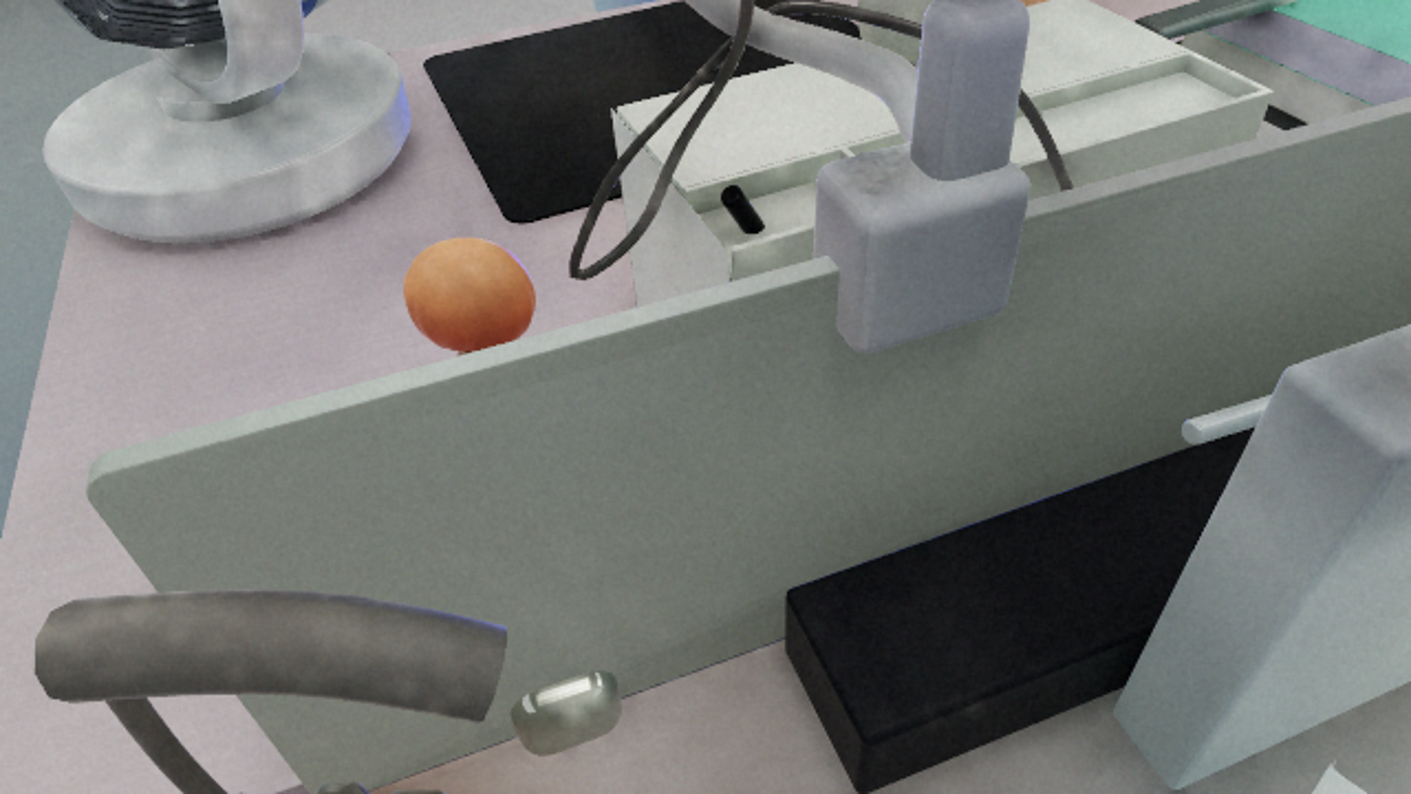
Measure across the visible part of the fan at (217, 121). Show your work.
Physical size ≈ 21.6 cm
Endpoints: (55, 121), (409, 121)
Size in pixels = 409 − 55 = 354 px
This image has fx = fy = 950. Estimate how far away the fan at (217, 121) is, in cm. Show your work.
Distance from the camera = focal length × physical size ÷ size in pixels = 950 × 21.6 ÷ 354 = 58.0 cm
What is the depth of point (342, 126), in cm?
55.8
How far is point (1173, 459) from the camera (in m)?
0.341
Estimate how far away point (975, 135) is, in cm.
21.6
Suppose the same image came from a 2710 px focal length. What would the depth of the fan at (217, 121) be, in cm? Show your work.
Distance from the camera = focal length × physical size ÷ size in pixels = 2710 × 21.6 ÷ 354 = 165.4 cm
